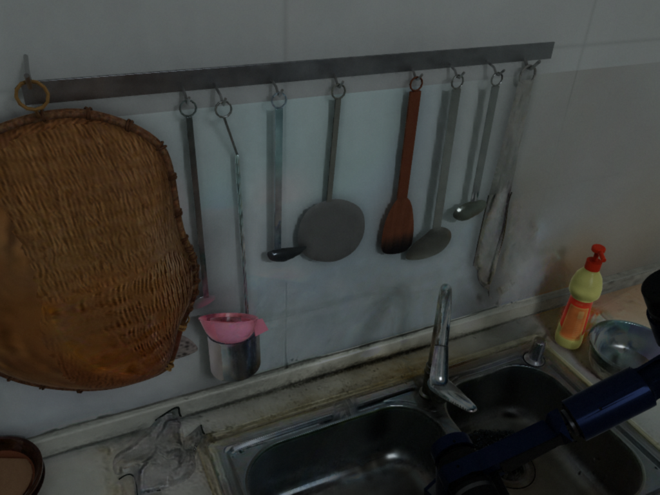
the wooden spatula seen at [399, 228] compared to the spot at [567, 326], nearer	The wooden spatula seen at [399, 228]
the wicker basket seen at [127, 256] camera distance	80.1cm
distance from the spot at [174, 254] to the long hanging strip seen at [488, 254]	69.8cm
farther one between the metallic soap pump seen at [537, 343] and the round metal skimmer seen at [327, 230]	The metallic soap pump
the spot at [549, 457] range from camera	126.7cm
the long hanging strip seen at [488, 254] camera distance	126.0cm
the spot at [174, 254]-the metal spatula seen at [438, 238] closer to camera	The spot at [174, 254]
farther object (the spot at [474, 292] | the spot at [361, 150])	The spot at [474, 292]
